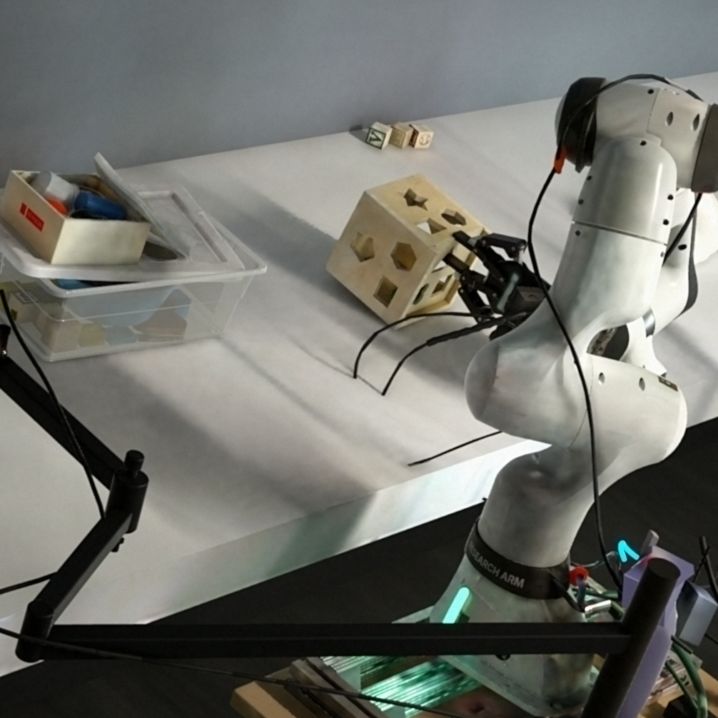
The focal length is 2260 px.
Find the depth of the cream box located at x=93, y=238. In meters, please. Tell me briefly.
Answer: I'd estimate 2.76 m.
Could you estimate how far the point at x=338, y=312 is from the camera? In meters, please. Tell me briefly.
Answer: 3.14 m from the camera.
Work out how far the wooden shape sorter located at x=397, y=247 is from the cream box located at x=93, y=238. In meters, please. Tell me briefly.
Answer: That's roughly 0.52 m.
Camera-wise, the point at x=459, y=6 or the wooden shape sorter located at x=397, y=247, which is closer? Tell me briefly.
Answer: The wooden shape sorter located at x=397, y=247.
